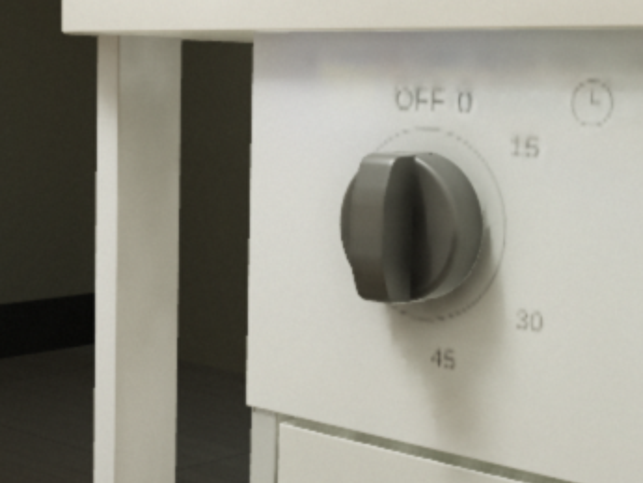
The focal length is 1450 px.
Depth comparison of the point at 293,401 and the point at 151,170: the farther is the point at 151,170.
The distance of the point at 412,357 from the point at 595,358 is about 6 cm.
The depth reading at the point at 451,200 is 37 cm.
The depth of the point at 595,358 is 36 cm.
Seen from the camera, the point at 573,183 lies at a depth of 36 cm.
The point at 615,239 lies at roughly 36 cm from the camera.
